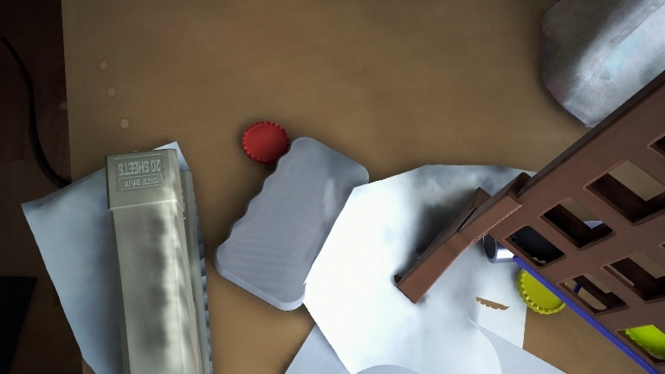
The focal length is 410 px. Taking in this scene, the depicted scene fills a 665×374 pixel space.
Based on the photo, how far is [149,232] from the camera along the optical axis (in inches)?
7.82

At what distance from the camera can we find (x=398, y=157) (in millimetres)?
304

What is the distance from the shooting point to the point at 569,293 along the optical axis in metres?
0.216

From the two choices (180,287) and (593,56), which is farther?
(593,56)

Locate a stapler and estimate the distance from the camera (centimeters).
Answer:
(159, 242), 19.8 centimeters

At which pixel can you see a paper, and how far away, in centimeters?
[509,355], 25.0 centimeters

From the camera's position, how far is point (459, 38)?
37.1cm

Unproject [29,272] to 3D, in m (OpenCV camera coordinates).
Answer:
(-0.670, 0.189, 0.915)

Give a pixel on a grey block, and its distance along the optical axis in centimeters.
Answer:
(274, 218), 24.7 centimeters

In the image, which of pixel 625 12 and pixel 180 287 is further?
pixel 625 12

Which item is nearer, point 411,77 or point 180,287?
point 180,287

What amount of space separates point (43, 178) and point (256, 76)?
955 mm

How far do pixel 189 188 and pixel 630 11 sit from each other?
338 mm

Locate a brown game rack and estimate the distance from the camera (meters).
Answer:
(625, 306), 0.195 meters

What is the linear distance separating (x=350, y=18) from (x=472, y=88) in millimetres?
122

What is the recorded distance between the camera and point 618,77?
1.095ft

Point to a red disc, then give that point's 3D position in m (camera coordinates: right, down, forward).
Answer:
[268, 138], at (-0.044, -0.034, 0.288)

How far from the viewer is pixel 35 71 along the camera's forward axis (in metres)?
1.146

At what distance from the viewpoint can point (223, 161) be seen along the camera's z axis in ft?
0.921

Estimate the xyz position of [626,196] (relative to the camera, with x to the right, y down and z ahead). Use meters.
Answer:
(0.122, 0.004, 0.171)

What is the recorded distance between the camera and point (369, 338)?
0.786 feet

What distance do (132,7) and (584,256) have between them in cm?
35.5
